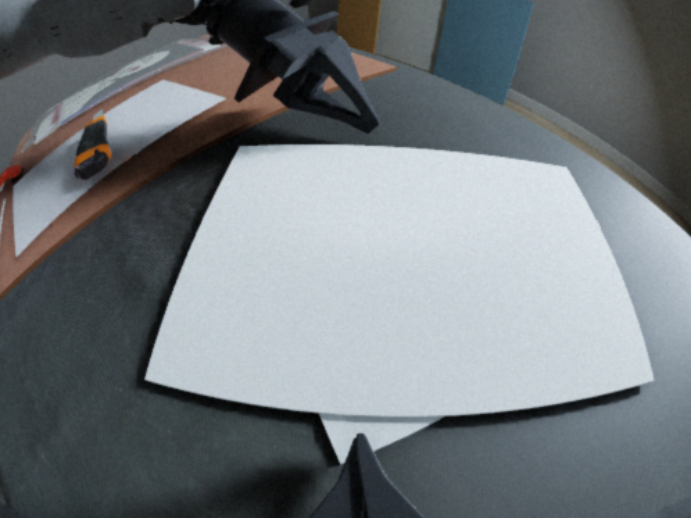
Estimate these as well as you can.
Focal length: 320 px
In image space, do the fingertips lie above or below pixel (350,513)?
above
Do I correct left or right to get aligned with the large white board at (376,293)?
right
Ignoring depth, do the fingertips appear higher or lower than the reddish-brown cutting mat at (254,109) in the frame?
lower
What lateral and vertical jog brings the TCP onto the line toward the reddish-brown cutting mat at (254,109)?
left 0.107 m; up 0.175 m
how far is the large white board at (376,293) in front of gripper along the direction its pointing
roughly 0.066 m
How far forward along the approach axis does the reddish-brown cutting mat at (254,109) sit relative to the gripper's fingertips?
roughly 0.240 m
